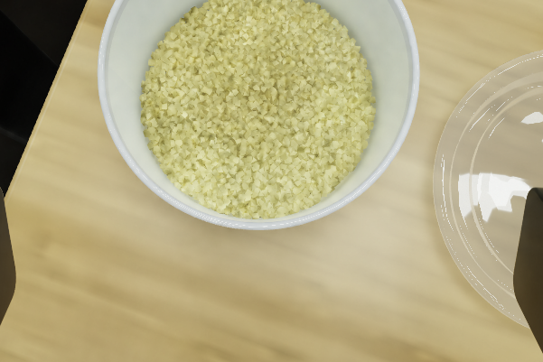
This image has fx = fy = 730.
Question: Find: distance between gripper tips and the spot at pixel (310, 257).
Answer: 4 inches

Question: The spot at pixel (374, 196) is on the left or the right of the end effector?
Answer: Right

Question: Is the spot at pixel (379, 92) located on the left relative to the gripper in this image?
Answer: No

Question: How far to go forward till I'm level with the spot at pixel (374, 196)?
Answer: 4 inches

Question: Vertically, in the tool's frame, how far is it from the tool tip's line to the spot at pixel (374, 196)?
Answer: Down 2 inches

